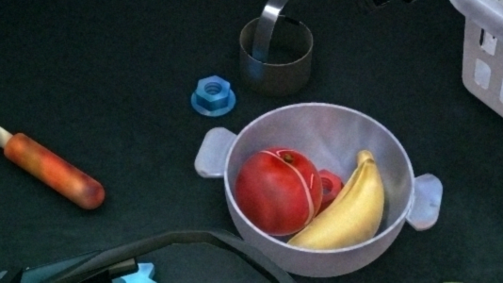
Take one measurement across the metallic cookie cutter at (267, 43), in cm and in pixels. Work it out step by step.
Actual span ≈ 5.5 cm
Opposite edges: (240, 43), (312, 43)
Span in pixels = 312 - 240 = 72 px
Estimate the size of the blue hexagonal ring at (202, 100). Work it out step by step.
Actual span ≈ 3.0 cm
Opposite edges: (205, 115), (223, 79)
Span in pixels = √((223 - 205)² + (115 - 79)²) = 40 px
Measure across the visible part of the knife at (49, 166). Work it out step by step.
Actual span ≈ 1.9 cm
Opposite edges: (41, 180), (57, 155)
Span in pixels = √((57 - 41)² + (180 - 155)²) = 30 px
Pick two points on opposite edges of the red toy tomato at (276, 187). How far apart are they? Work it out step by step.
Actual span ≈ 5.5 cm
Opposite edges: (248, 159), (310, 221)
Span in pixels = √((310 - 248)² + (221 - 159)²) = 88 px
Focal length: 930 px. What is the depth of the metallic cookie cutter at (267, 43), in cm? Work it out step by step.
Depth = focal length × actual span / span in pixels = 930 × 5.5 / 72 = 71.0 cm
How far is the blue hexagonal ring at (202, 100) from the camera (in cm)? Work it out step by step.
Depth = focal length × actual span / span in pixels = 930 × 3.0 / 40 = 69.8 cm
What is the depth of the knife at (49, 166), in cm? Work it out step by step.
Depth = focal length × actual span / span in pixels = 930 × 1.9 / 30 = 58.9 cm
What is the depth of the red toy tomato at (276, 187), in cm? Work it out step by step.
Depth = focal length × actual span / span in pixels = 930 × 5.5 / 88 = 58.1 cm
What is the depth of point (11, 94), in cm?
68.7
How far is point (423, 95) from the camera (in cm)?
70.9
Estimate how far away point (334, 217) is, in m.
0.583
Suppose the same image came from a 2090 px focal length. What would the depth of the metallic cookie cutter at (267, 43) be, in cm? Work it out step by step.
Depth = focal length × actual span / span in pixels = 2090 × 5.5 / 72 = 159.7 cm
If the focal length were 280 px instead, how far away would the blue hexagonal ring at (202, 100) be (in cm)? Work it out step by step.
Depth = focal length × actual span / span in pixels = 280 × 3.0 / 40 = 21.0 cm
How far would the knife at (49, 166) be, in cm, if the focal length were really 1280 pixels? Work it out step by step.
Depth = focal length × actual span / span in pixels = 1280 × 1.9 / 30 = 81.1 cm
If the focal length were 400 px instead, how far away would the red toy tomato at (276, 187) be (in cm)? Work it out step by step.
Depth = focal length × actual span / span in pixels = 400 × 5.5 / 88 = 25.0 cm
